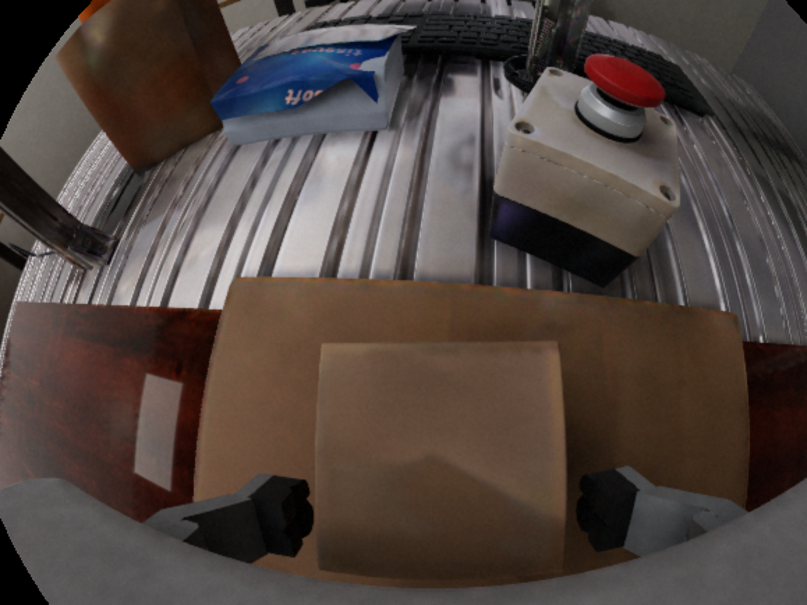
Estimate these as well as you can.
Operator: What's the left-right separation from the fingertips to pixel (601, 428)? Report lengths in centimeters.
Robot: 6.8 cm right.
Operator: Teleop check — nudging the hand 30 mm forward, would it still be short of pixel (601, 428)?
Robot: yes
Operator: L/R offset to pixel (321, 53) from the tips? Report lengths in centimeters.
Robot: Estimate: 8.5 cm left.
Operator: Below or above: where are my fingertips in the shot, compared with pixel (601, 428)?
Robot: In the shot, the fingertips are below pixel (601, 428).
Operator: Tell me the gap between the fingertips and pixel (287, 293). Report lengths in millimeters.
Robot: Looks like 119 mm.
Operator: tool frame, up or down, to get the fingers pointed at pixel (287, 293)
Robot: You'd move up.
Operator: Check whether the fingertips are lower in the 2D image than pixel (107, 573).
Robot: No.
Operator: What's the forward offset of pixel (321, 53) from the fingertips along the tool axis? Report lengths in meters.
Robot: Pixel (321, 53): 0.085 m.
